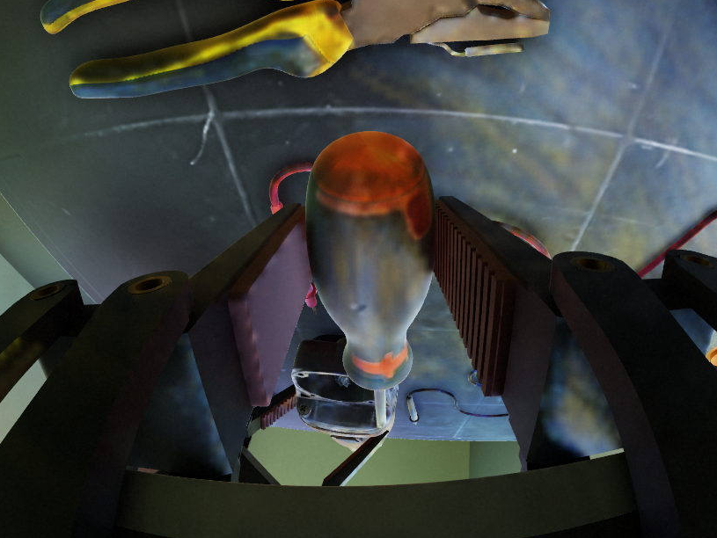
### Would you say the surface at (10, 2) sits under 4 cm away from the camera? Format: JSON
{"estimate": false}

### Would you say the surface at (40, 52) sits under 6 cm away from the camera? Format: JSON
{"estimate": false}

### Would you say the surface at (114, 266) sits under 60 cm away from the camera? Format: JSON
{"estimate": true}

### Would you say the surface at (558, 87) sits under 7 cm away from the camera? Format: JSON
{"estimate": false}

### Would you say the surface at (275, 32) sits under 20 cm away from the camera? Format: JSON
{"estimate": true}

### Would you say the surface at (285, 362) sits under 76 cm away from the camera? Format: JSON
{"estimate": true}

